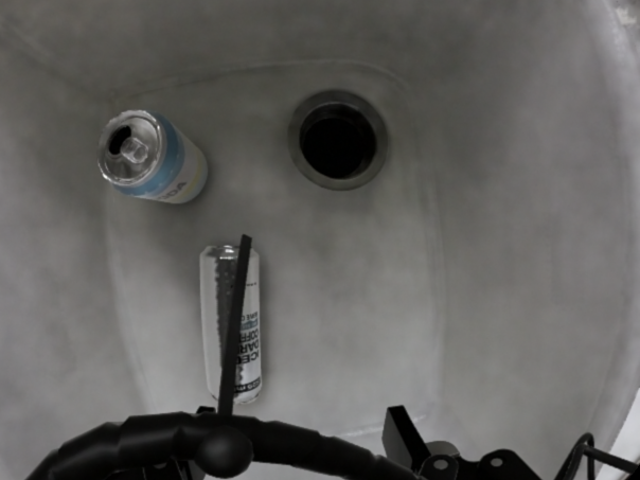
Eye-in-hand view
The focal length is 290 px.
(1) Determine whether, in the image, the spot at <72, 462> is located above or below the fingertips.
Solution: below
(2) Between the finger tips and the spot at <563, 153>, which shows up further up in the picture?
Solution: the spot at <563, 153>
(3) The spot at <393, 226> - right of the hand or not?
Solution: yes
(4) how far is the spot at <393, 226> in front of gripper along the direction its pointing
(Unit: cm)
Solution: 19.0
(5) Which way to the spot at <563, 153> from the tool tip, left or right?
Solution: right
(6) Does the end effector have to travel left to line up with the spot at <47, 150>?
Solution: yes
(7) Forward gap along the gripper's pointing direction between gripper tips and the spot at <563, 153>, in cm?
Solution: 0.6
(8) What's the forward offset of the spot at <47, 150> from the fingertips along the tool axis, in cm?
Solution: 7.3
